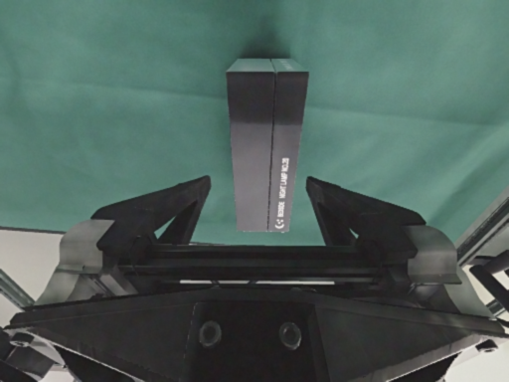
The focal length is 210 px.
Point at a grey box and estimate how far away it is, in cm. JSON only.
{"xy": [256, 126], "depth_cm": 15.1}
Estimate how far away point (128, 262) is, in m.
0.085
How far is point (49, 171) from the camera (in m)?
0.284
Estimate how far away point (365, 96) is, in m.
0.221
